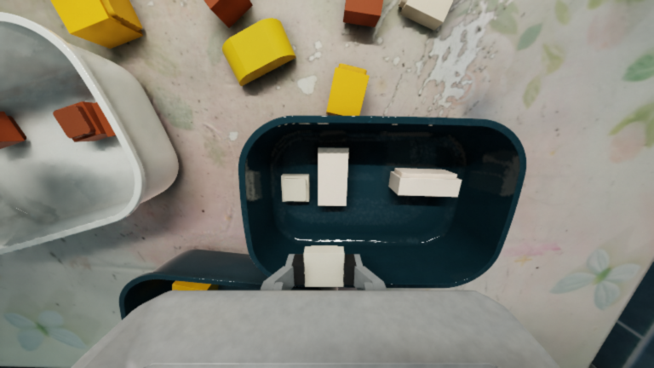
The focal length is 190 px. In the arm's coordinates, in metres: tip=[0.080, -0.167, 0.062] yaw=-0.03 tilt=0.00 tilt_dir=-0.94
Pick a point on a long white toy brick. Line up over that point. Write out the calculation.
Long white toy brick: pixel (327, 185)
Spot straight below the gripper: (325, 218)
Offset right in the image ~ 0.002 m
Offset up in the image ~ 0.051 m
Image right, in the arm's axes = (cos(yaw), sin(yaw)) = (cos(-0.03), sin(-0.03)) = (1.000, -0.030)
Image up, in the arm's axes = (-sin(yaw), cos(yaw)) = (0.030, 1.000)
Move = offset right * image right + offset up * image up = 0.002 * (1.000, -0.030) + 0.051 * (0.030, 1.000) = (0.004, 0.051) m
New position = tip + move = (0.080, -0.167) + (0.004, 0.051) = (0.084, -0.116) m
Length of the move = sqrt(0.004**2 + 0.051**2) = 0.051 m
Already lined up (within 0.02 m)? 0.051 >= 0.02, so no
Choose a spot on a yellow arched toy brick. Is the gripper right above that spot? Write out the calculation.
Yellow arched toy brick: pixel (266, 38)
Spot straight below the gripper: (325, 218)
Offset right in the image ~ -0.053 m
Offset up in the image ~ 0.187 m
Image right, in the arm's axes = (cos(yaw), sin(yaw)) = (cos(-0.03), sin(-0.03)) = (1.000, -0.030)
Image up, in the arm's axes = (-sin(yaw), cos(yaw)) = (0.030, 1.000)
Move = offset right * image right + offset up * image up = -0.053 * (1.000, -0.030) + 0.187 * (0.030, 1.000) = (-0.047, 0.189) m
New position = tip + move = (0.080, -0.167) + (-0.047, 0.189) = (0.033, 0.022) m
Length of the move = sqrt((-0.047)**2 + 0.189**2) = 0.195 m
Lined up (within 0.02 m)? 0.195 >= 0.02, so no
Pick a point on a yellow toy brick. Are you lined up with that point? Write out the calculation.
Yellow toy brick: pixel (341, 87)
Spot straight below the gripper: (325, 218)
Offset right in the image ~ 0.016 m
Offset up in the image ~ 0.146 m
Image right, in the arm's axes = (cos(yaw), sin(yaw)) = (cos(-0.03), sin(-0.03)) = (1.000, -0.030)
Image up, in the arm's axes = (-sin(yaw), cos(yaw)) = (0.030, 1.000)
Move = offset right * image right + offset up * image up = 0.016 * (1.000, -0.030) + 0.146 * (0.030, 1.000) = (0.020, 0.146) m
New position = tip + move = (0.080, -0.167) + (0.020, 0.146) = (0.100, -0.021) m
Length of the move = sqrt(0.020**2 + 0.146**2) = 0.147 m
Lined up (within 0.02 m)? 0.147 >= 0.02, so no
